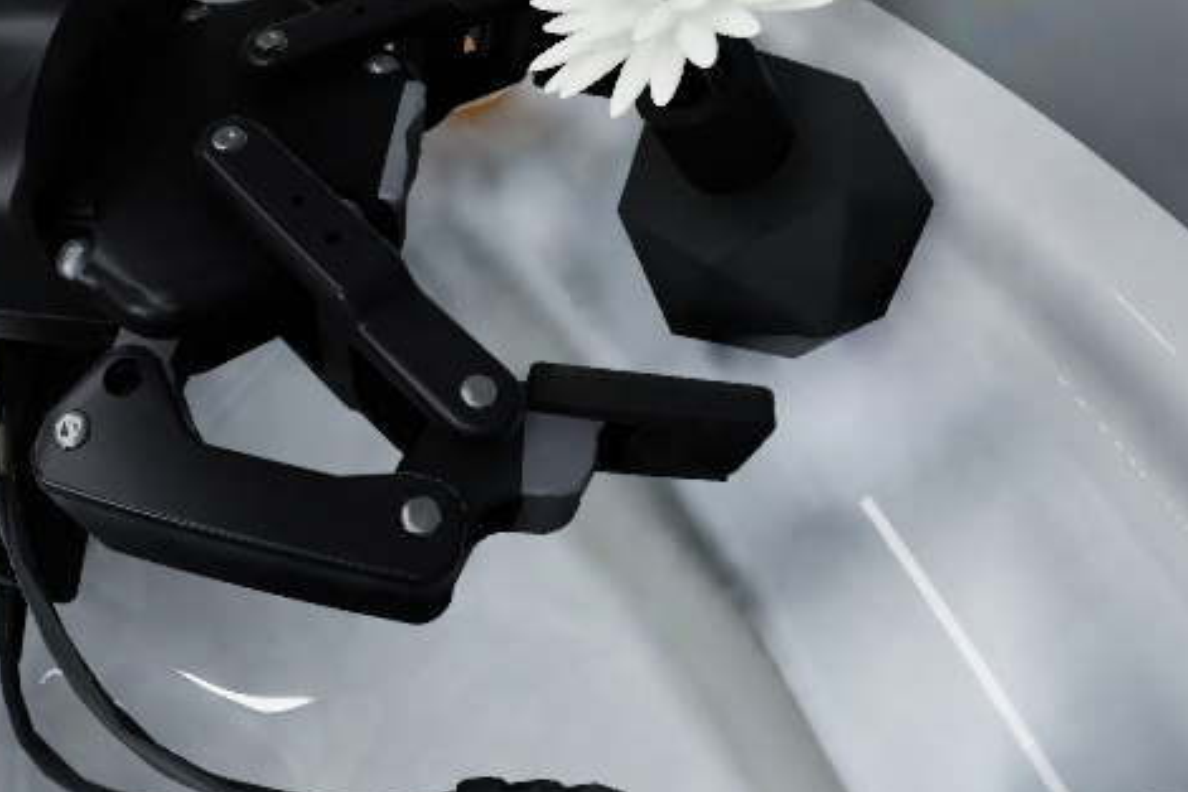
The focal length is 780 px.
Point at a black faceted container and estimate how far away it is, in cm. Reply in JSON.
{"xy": [800, 248], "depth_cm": 12.2}
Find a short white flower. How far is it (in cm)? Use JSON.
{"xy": [667, 13], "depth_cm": 7.7}
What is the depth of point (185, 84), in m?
0.119
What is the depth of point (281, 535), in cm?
8.4
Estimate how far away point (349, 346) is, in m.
0.106
